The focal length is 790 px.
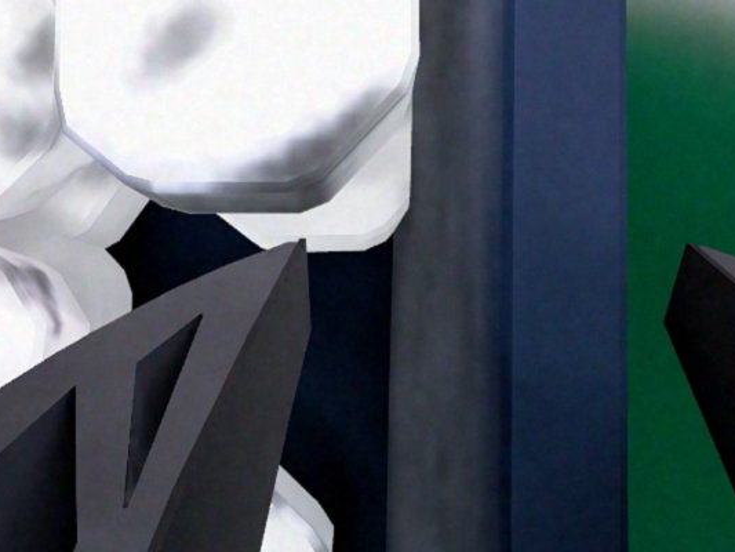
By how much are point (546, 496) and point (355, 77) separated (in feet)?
0.151

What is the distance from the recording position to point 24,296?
0.328 ft

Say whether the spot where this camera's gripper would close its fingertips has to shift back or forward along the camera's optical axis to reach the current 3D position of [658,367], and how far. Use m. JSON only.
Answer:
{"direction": "forward", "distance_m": 0.062}

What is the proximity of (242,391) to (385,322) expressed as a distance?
0.078 metres

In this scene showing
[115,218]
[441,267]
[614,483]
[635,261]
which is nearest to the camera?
[614,483]

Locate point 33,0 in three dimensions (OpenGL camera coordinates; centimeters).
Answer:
(-4.0, 3.3, -9.5)

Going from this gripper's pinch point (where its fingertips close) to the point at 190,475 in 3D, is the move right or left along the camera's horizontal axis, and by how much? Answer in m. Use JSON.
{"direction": "left", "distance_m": 0.022}

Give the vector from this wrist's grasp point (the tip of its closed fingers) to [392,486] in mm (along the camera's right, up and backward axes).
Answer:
(-8, -28, -43)

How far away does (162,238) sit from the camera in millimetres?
134

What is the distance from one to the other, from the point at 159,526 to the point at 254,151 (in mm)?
49

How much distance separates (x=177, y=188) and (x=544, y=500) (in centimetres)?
4.8

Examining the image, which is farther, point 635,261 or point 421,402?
point 635,261

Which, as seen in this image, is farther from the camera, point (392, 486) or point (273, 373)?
point (392, 486)

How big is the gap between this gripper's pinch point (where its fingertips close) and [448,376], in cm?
0.7

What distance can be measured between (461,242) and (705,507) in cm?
9.3

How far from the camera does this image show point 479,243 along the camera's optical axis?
0.075 metres

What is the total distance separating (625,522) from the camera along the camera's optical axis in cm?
6.6

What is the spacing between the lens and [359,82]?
0.083 m

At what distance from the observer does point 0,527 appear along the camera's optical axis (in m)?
0.049

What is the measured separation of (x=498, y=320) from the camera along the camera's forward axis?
2.66 inches

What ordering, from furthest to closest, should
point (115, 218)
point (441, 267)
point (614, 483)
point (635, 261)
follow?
point (635, 261), point (115, 218), point (441, 267), point (614, 483)

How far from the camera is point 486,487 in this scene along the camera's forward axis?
0.070m

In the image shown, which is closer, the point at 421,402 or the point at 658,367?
the point at 421,402

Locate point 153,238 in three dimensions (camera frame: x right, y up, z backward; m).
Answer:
(-0.036, 0.006, -0.134)

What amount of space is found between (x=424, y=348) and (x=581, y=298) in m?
0.038

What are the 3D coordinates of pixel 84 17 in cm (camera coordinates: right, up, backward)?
(-3.0, 2.7, -8.3)

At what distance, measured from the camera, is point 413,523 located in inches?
4.20
